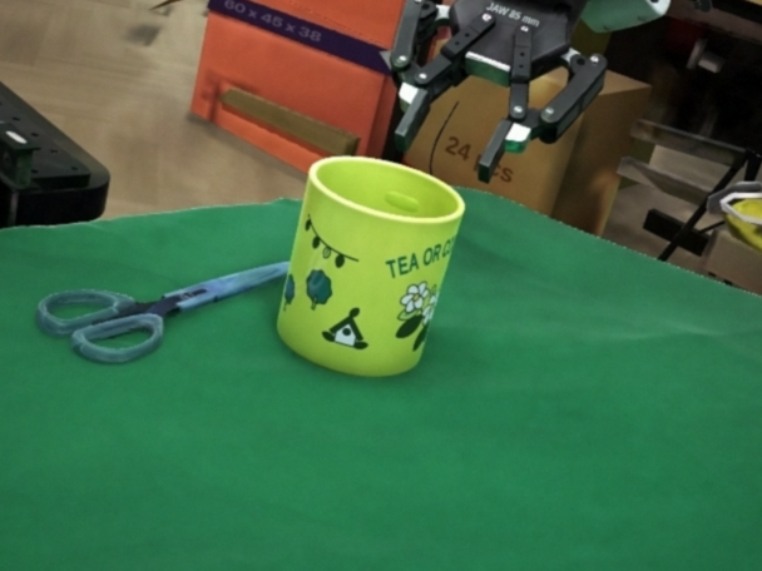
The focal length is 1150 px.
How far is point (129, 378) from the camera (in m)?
0.560
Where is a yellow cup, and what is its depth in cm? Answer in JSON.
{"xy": [357, 281], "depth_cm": 59.2}
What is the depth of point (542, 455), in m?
0.569
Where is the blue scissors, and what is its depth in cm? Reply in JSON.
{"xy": [151, 317], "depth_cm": 60.8}
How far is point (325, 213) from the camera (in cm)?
59.2
